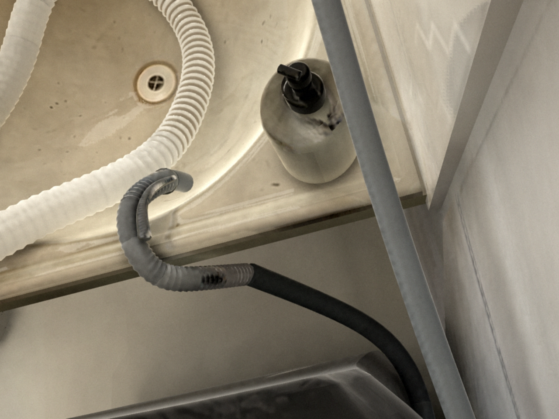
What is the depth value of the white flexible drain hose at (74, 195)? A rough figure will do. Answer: 58 cm.
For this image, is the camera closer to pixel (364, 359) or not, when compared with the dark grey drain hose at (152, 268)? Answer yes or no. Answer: No.
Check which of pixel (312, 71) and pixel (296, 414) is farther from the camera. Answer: Pixel (312, 71).
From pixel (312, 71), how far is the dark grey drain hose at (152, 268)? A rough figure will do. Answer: 21 cm.
